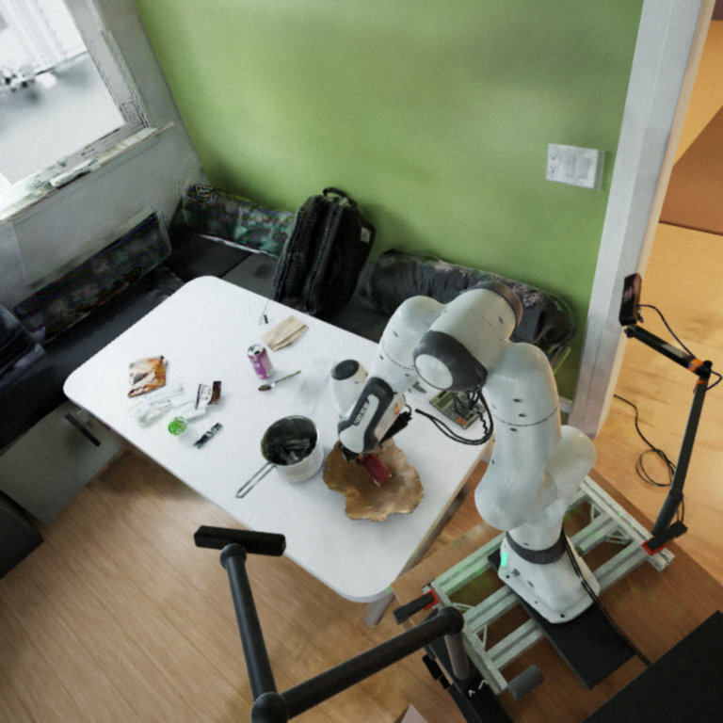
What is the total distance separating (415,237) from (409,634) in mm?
1747

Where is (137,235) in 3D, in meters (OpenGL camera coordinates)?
(-1.125, 0.633, -2.714)

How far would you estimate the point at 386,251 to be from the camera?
2330mm

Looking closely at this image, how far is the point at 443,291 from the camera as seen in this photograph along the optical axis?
2117 millimetres

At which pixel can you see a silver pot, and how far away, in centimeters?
(307,470), 154.7 centimeters

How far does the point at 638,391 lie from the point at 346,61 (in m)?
1.863

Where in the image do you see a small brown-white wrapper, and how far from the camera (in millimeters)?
(215,391), 1867 millimeters

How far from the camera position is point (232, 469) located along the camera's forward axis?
165.4cm

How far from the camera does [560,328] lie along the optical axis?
1.950 meters

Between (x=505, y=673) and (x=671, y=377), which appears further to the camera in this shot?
(x=671, y=377)

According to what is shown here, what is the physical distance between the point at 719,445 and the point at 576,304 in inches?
35.66

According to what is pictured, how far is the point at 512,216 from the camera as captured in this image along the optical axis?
6.274ft

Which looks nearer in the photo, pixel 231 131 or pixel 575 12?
pixel 575 12

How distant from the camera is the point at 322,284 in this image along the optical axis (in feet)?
7.233

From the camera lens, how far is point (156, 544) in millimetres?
2362

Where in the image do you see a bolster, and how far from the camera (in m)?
[227,215], 2.753 m

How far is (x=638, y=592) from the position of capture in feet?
3.950

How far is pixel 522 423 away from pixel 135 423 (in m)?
1.448

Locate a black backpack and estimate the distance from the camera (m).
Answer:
[321,244], 2.223 m

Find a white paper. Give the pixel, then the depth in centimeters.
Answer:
(315, 377), 185.2 centimeters

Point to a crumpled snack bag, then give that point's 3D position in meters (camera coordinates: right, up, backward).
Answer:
(140, 377), at (-0.810, -0.057, -1.979)

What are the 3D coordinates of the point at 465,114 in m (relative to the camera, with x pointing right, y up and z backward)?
(0.342, 0.813, -1.773)
